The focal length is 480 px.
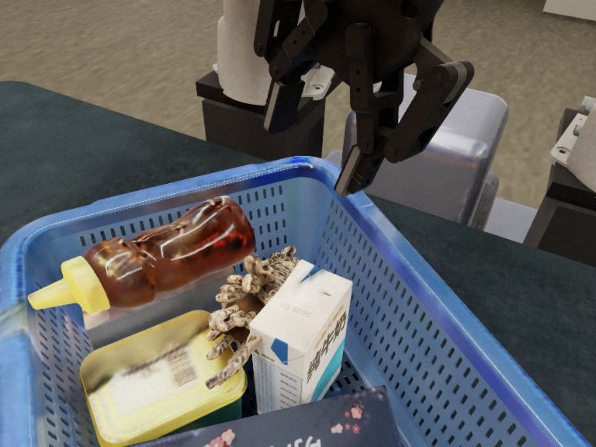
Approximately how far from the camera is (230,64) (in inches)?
26.45

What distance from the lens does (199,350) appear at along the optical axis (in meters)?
0.33

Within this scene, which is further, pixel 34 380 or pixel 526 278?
pixel 526 278

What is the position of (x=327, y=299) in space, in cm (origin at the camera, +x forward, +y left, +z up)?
(29.9, -1.8, -4.7)

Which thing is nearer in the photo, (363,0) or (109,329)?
(363,0)

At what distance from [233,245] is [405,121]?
15.4 cm

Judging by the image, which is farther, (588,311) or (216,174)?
(588,311)

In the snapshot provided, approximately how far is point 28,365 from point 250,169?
21.7 cm

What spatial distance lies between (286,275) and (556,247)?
0.39m

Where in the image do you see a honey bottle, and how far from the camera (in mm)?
(136, 278), 307 mm

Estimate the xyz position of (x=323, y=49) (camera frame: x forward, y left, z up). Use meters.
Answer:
(0.274, -0.015, 0.099)

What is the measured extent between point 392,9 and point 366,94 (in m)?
0.04

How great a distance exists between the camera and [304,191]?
0.43m

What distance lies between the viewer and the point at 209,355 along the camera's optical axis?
0.30 meters

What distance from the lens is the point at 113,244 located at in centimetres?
31.3

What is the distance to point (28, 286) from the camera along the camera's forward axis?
314mm

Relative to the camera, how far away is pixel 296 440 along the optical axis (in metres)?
0.28

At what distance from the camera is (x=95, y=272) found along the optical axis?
0.30m
